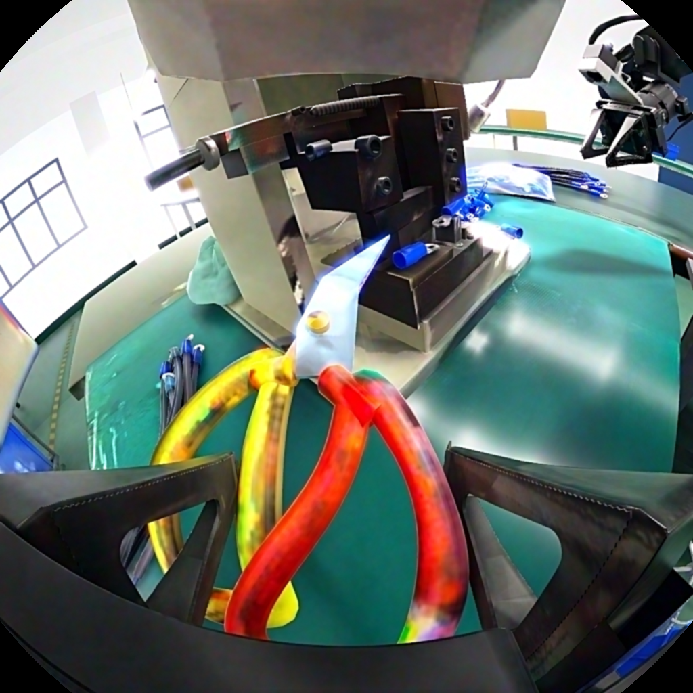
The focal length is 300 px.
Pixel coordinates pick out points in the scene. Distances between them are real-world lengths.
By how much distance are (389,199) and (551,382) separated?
0.17m

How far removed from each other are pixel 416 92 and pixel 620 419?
255 mm

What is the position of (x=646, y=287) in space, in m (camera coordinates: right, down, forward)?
(0.357, -0.070, 0.232)

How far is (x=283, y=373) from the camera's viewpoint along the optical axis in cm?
9.5

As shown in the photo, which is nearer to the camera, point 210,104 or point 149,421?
point 210,104

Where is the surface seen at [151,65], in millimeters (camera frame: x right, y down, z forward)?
(-192, -276, 161)

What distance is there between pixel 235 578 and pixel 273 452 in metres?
0.13

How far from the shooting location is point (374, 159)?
12.2 cm

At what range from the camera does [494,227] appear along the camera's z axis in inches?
11.53

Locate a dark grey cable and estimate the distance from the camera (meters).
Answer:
(186, 382), 0.258 meters

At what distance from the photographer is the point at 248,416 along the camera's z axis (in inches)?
9.31

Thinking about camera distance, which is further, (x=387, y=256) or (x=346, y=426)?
(x=387, y=256)

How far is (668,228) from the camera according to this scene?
322mm

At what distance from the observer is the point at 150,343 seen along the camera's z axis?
0.37 metres

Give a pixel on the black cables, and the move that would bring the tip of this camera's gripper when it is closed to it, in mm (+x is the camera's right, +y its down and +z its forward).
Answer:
[576, 183], offset (541, -421, 409)

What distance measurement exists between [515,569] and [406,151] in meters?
0.20

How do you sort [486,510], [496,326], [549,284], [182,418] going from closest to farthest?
[182,418] → [486,510] → [496,326] → [549,284]

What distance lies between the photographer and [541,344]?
8.67 inches

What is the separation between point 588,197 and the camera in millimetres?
460
